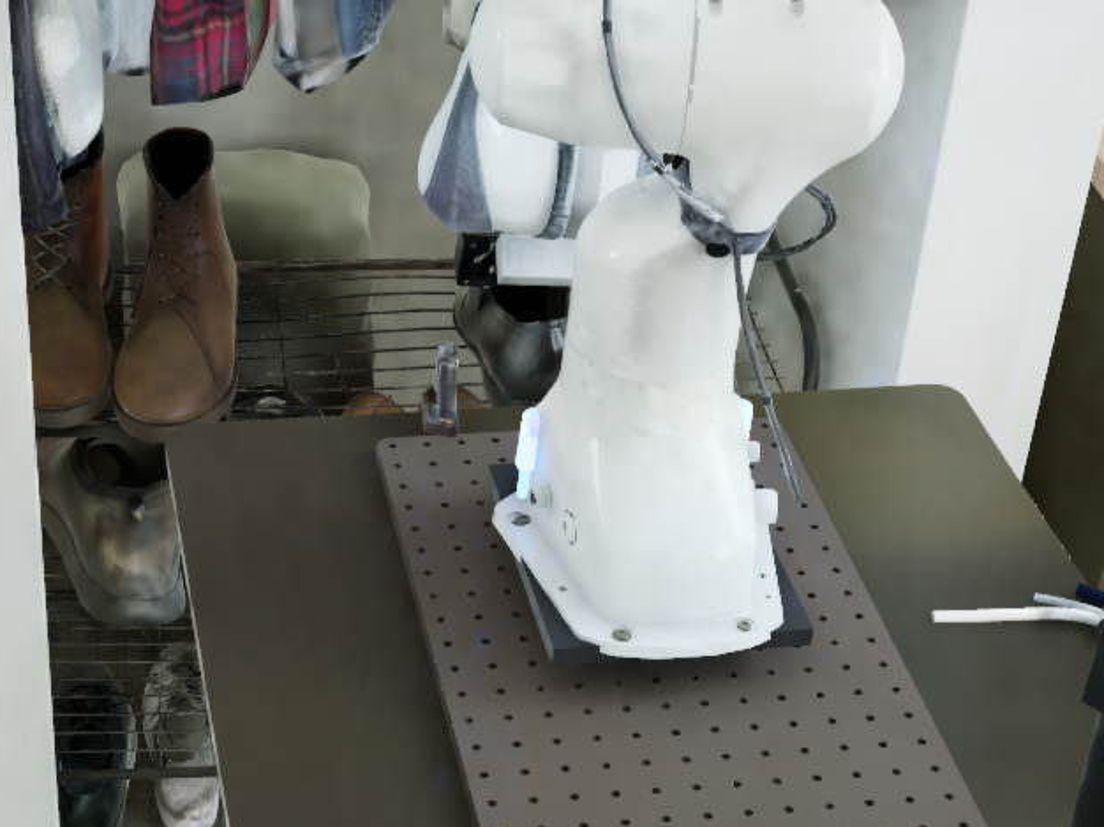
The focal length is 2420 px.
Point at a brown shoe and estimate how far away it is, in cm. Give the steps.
Location: (170, 330)
Opposite edges: (139, 280), (238, 294)
Size in pixels = sqrt((238 - 139)**2 + (294 - 280)**2) = 100 px
Physical size ~ 9.5 cm
Distance from the camera = focal length * physical size / size in pixels = 2420 * 9.5 / 100 = 229.9 cm
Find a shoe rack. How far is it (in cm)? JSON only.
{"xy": [325, 263], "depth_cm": 238.9}
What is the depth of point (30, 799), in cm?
219.1
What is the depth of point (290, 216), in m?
2.472
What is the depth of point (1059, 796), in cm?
149.4
